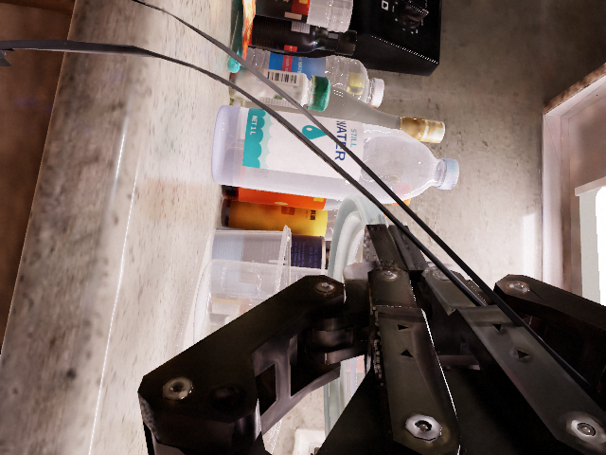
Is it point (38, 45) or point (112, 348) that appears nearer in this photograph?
point (38, 45)

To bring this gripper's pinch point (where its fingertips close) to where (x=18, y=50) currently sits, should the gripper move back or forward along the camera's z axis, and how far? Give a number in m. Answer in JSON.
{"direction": "forward", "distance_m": 0.039}

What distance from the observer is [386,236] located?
15.5 cm

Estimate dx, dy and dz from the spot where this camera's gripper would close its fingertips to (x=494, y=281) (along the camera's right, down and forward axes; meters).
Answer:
(0.317, 0.089, 0.644)

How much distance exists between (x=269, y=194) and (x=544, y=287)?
0.46 metres

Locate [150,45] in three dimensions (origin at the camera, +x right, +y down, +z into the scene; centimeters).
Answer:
(-6.5, -7.8, 19.2)

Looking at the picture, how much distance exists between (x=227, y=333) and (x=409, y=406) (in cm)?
4.4

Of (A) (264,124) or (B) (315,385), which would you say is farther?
(A) (264,124)

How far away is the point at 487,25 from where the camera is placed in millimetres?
904

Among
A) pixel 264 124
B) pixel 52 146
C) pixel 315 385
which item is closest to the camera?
pixel 315 385

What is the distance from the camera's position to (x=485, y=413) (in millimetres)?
83

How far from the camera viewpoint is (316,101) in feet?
1.71

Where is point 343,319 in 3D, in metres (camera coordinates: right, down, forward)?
(0.011, 0.024, 0.118)

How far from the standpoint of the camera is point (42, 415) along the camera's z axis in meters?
0.16

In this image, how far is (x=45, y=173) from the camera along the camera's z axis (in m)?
0.17

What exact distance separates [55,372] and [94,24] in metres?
0.14

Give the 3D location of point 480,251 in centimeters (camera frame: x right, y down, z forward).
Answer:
(32.4, 4.4, 82.2)

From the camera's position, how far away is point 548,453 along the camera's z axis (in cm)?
7.1

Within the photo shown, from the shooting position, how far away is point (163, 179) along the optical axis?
0.763ft

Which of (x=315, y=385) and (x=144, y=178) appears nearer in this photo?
(x=315, y=385)

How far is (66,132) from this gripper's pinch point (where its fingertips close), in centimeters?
13.1

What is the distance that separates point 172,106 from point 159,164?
36 millimetres

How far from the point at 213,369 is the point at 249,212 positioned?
20.44 inches

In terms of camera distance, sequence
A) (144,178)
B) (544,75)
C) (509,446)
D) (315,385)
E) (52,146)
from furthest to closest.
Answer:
1. (544,75)
2. (144,178)
3. (52,146)
4. (315,385)
5. (509,446)

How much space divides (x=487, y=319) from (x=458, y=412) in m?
0.02

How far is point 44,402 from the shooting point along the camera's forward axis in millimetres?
157

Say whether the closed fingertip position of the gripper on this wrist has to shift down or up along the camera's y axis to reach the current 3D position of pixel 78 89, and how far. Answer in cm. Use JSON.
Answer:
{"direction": "up", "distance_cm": 6.3}
